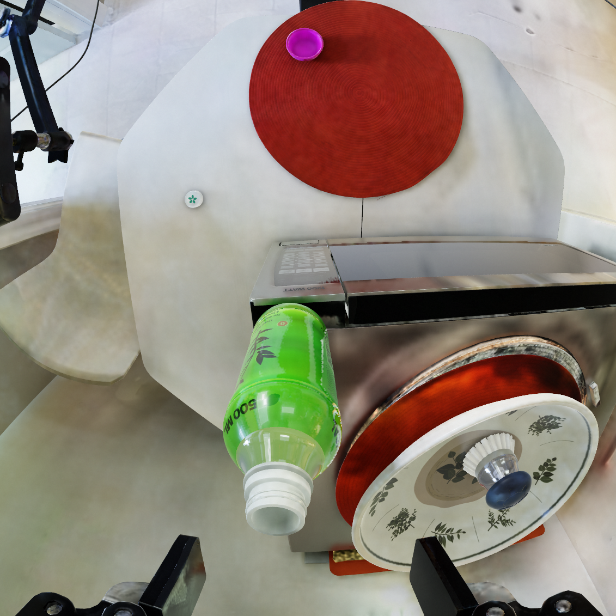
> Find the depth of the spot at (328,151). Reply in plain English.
The image puts the spot at (328,151) at a depth of 0.524 m.
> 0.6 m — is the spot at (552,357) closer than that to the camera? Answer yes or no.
yes
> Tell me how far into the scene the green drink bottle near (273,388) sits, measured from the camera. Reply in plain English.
The distance between the lens and the green drink bottle near (273,388) is 0.167 m.
